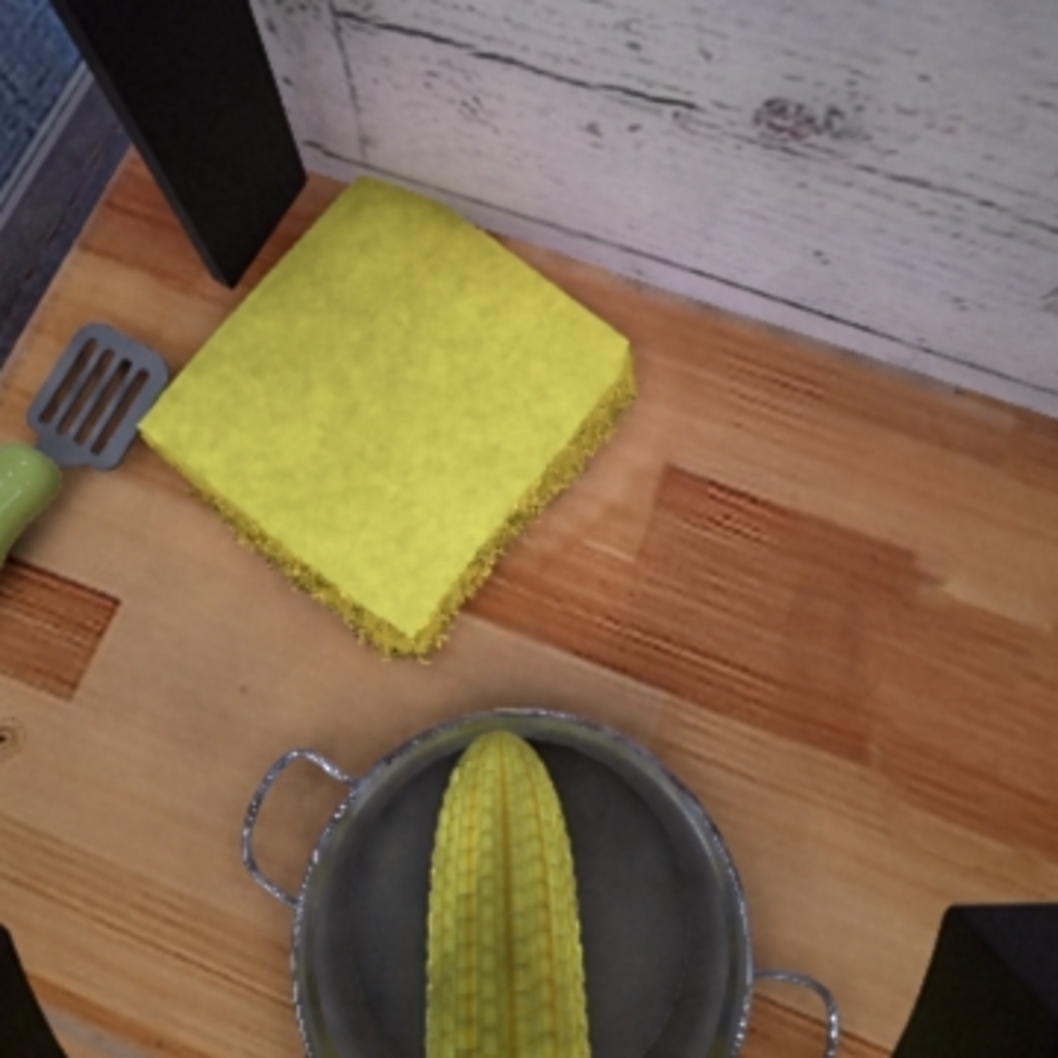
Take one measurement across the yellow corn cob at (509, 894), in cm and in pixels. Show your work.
True size: about 3.2 cm
Endpoints: (429, 894), (576, 894)
Size in pixels = 576 - 429 = 147 px
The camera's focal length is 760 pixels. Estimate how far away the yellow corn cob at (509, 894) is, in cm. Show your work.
Distance from the camera = focal length * true size / size in pixels = 760 * 3.2 / 147 = 16.5 cm
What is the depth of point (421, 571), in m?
0.20
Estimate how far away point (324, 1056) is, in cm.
16.5
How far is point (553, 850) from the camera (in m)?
0.17
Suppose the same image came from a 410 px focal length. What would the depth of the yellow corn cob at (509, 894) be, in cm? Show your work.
Distance from the camera = focal length * true size / size in pixels = 410 * 3.2 / 147 = 8.9 cm
